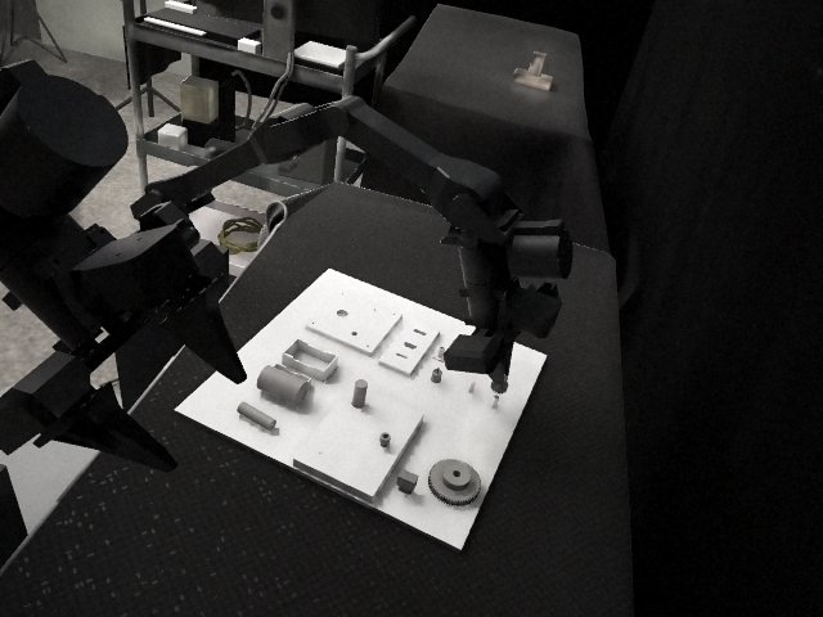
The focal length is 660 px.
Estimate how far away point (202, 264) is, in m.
0.47
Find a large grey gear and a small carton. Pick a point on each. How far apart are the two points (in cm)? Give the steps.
Large grey gear: at (445, 476), depth: about 77.3 cm
Small carton: at (199, 103), depth: about 206.0 cm
Gap in the image plane: about 108.8 cm
Depth gap = 206.0 - 77.3 = 128.7 cm
Distance = sqrt(gap in the image plane^2 + depth gap^2) = sqrt(108.8^2 + 128.7^2) = 168.5 cm
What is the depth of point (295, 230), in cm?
119.2
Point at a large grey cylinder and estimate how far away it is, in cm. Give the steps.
Position in the image: (268, 383)
Edges: (259, 374), (305, 395)
Size in pixels = sqrt((305 - 259)^2 + (395 - 374)^2) = 51 px
Physical size: about 6.4 cm
Distance = focal length * physical size / size in pixels = 660 * 6.4 / 51 = 82.8 cm
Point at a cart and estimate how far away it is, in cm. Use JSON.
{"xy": [148, 55], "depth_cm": 198.4}
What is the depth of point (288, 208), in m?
1.23
